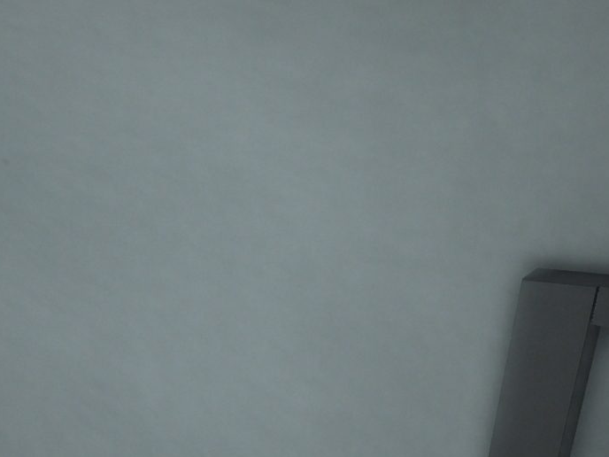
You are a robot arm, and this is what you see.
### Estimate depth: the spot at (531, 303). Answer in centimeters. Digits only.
19.9

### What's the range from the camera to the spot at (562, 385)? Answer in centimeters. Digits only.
20.0

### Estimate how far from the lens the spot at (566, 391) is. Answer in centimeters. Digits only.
19.9

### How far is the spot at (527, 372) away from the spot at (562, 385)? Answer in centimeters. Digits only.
0.8

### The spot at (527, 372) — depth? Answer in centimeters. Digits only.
20.5

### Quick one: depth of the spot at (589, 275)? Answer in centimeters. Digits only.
19.5

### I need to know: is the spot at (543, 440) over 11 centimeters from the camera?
yes

